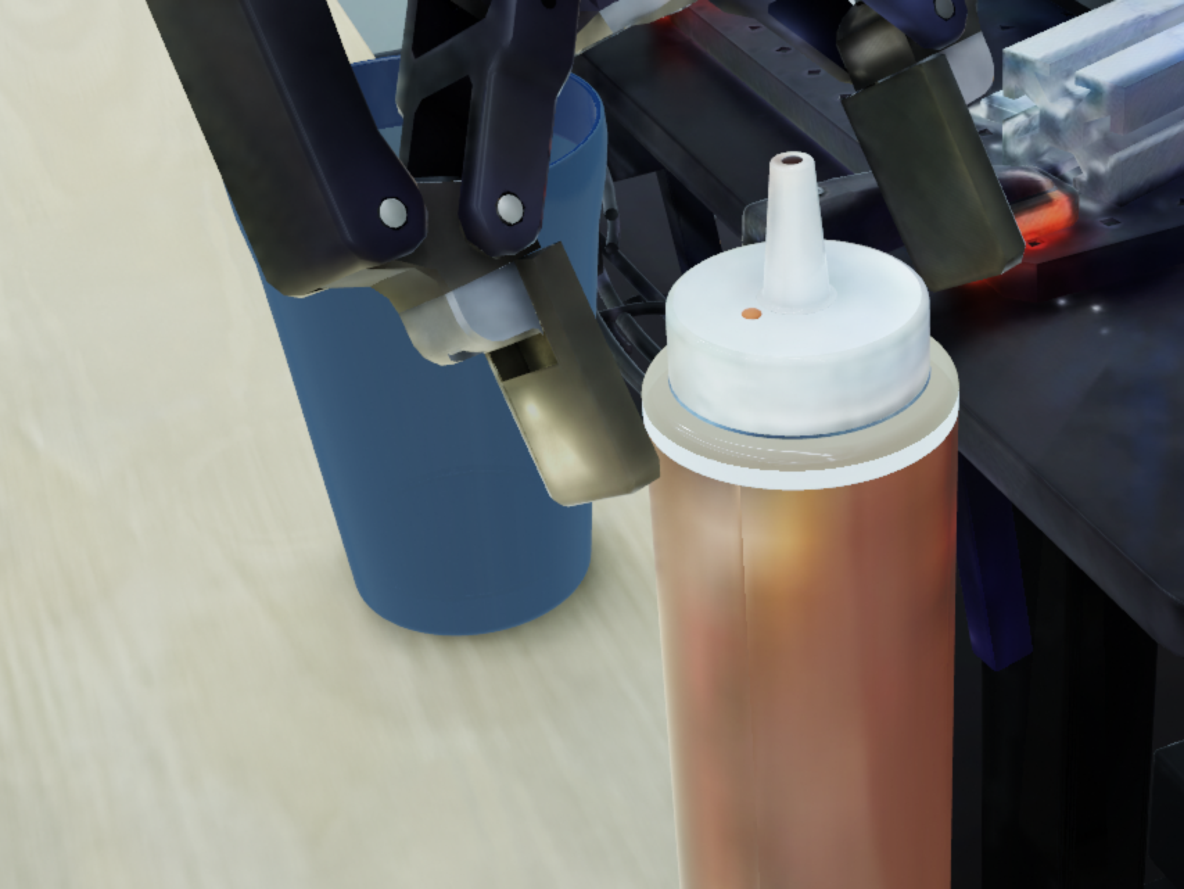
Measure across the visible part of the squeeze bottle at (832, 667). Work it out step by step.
Physical size ≈ 4.7 cm
Endpoints: (662, 667), (953, 667)
Size in pixels = 953 - 662 = 291 px
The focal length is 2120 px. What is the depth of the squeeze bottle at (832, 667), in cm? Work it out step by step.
Distance from the camera = focal length * physical size / size in pixels = 2120 * 4.7 / 291 = 34.2 cm
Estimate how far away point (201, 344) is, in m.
0.643
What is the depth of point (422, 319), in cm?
30.3
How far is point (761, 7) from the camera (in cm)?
35.4
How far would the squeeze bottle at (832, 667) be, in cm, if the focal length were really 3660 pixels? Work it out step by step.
Distance from the camera = focal length * physical size / size in pixels = 3660 * 4.7 / 291 = 59.1 cm
